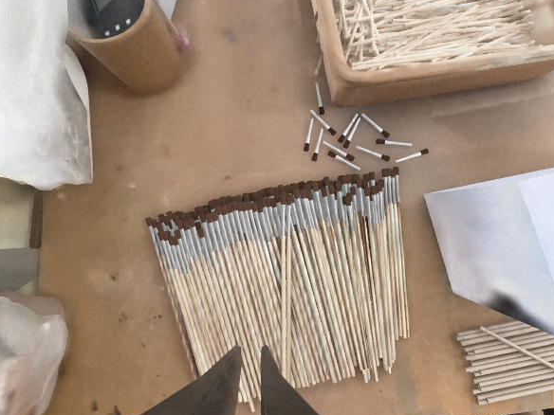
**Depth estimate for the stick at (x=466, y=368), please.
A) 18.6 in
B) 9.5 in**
B

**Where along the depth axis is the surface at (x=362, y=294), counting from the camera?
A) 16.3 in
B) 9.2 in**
B

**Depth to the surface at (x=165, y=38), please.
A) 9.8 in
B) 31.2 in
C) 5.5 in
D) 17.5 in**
A

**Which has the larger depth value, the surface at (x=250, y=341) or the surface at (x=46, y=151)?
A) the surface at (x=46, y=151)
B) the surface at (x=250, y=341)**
B

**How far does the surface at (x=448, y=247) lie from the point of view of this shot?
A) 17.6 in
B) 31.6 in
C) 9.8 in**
C

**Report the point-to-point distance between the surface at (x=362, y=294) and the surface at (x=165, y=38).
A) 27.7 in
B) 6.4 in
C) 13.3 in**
C

